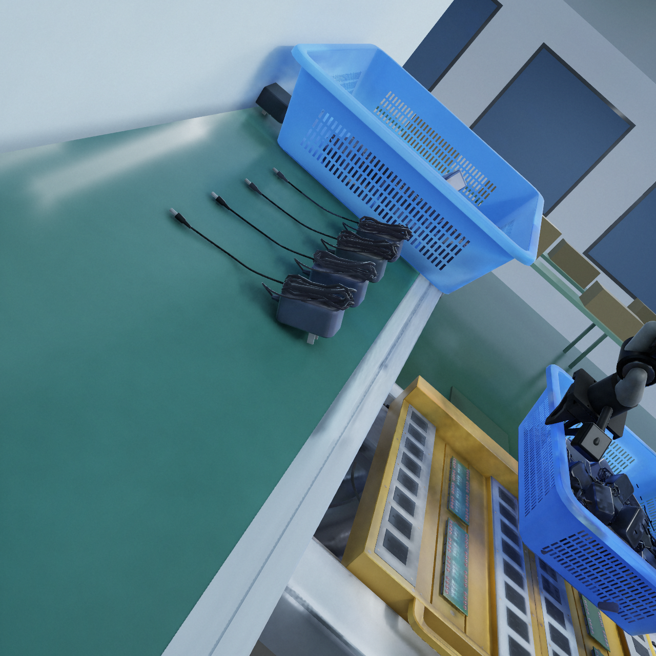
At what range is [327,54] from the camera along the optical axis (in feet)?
3.161

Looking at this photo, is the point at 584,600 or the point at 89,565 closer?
the point at 89,565

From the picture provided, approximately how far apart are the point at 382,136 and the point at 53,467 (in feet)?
2.006

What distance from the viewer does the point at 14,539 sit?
1.142ft

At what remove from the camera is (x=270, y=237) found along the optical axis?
2.461 feet

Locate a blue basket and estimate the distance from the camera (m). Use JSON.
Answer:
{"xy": [560, 498], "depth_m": 0.959}

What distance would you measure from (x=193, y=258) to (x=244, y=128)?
35.9 centimetres

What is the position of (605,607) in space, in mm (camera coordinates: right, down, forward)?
(416, 419, 1015)

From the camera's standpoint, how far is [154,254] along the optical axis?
0.593m

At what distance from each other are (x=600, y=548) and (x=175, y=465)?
30.19 inches

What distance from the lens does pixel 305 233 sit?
0.813 meters

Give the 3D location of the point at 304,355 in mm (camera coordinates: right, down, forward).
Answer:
(-22, 26, 632)

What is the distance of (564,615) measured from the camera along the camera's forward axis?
41.46 inches

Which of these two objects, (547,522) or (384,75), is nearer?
(547,522)

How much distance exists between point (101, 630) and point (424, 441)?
89.9 cm

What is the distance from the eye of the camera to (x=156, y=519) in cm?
40.9

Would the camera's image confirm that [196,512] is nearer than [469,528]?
Yes

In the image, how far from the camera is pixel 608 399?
0.987m

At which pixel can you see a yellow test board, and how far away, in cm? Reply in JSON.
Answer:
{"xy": [448, 555], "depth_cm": 96.0}
